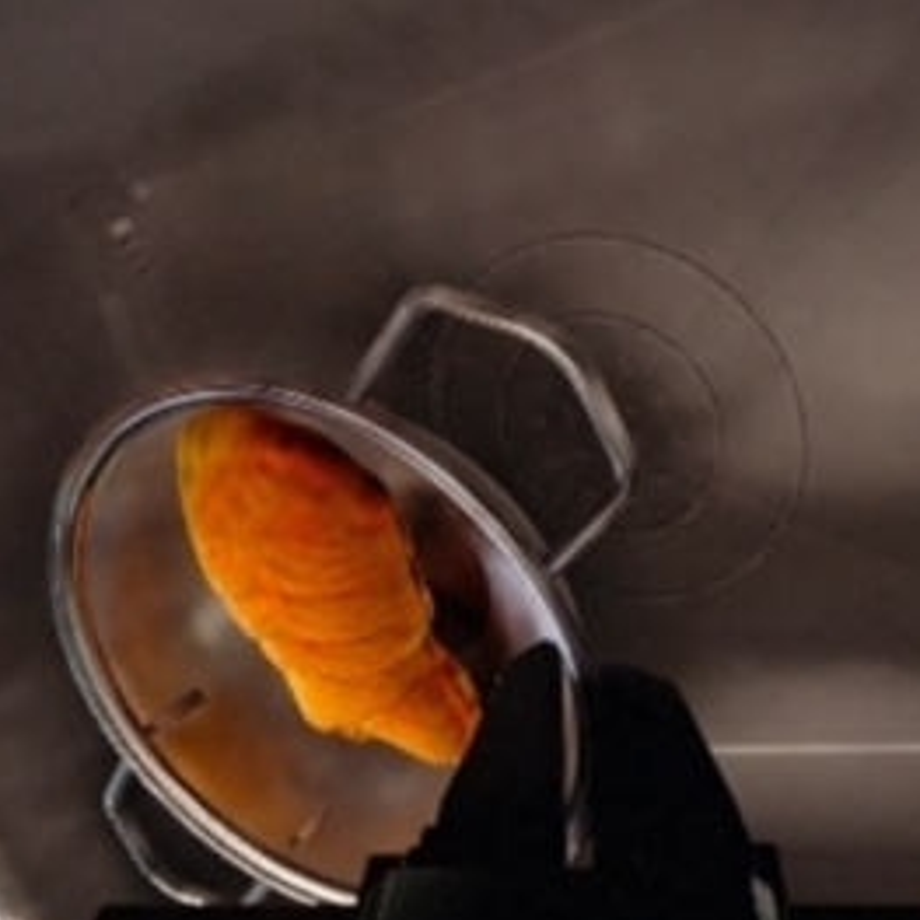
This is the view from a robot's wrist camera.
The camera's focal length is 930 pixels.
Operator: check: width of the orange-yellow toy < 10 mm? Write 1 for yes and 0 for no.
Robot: 0
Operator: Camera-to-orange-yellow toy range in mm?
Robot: approx. 122 mm
